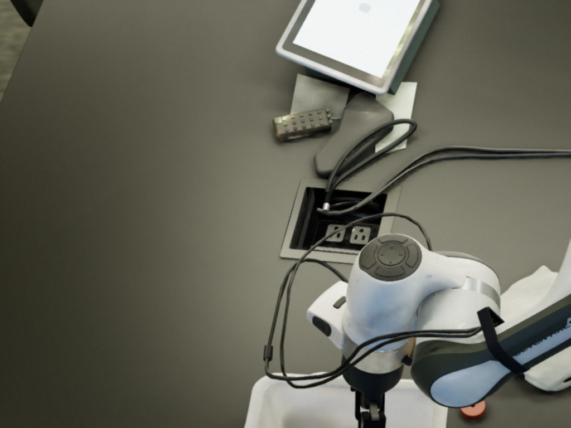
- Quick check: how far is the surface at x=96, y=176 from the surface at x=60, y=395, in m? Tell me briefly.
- Close to 0.41 m.
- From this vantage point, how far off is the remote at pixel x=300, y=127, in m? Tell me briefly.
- Around 2.98 m.
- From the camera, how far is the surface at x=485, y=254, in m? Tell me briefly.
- 2.80 m or so.
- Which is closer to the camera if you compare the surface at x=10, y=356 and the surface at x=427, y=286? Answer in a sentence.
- The surface at x=427, y=286 is closer.
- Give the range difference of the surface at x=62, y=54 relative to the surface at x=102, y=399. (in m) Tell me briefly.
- 0.45 m behind.
